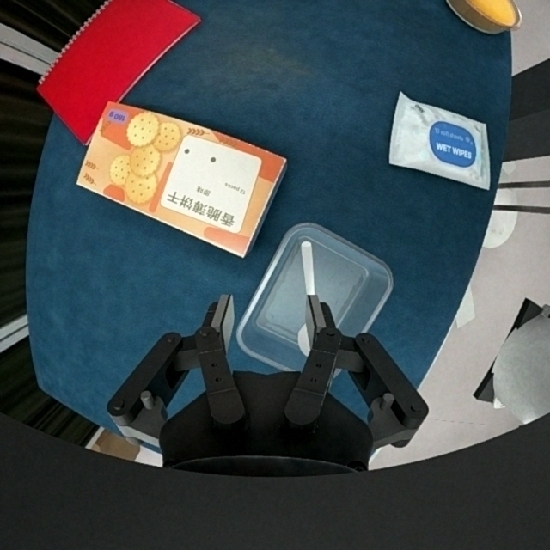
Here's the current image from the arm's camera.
Of the pair the red spiral notebook at (121, 28) and the surface at (292, 424), the one farther out is the red spiral notebook at (121, 28).
In camera coordinates, the food box at (122, 150) has a depth of 22.1cm.
From the lens, the white spoon at (308, 265) is about 28.2cm away.
The distance between the lens and the surface at (326, 428) is 9.2cm.
The nearer to the camera, of the surface at (300, 481) and the surface at (267, 173), is the surface at (300, 481).
Measured from the camera, the farther of the surface at (14, 260) and the surface at (449, 125) is the surface at (14, 260).
From the viewpoint of this photo, the surface at (216, 483) is 2.0cm away.
The estimated distance from the surface at (216, 483) to the red spiral notebook at (121, 28) is 43.6cm.
